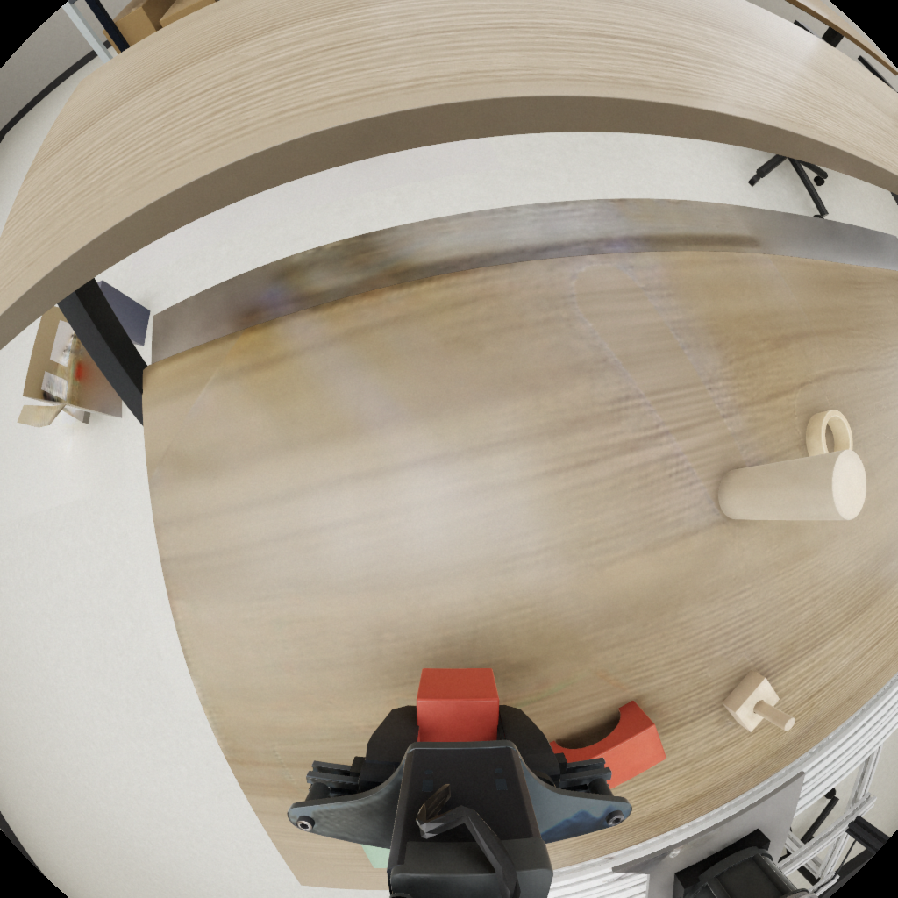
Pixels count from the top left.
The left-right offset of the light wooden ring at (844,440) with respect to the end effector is 27.7 centimeters to the right.
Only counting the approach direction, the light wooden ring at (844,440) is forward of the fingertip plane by 3.7 centimeters.
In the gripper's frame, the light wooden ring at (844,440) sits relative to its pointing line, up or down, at 12.7 centimeters up.
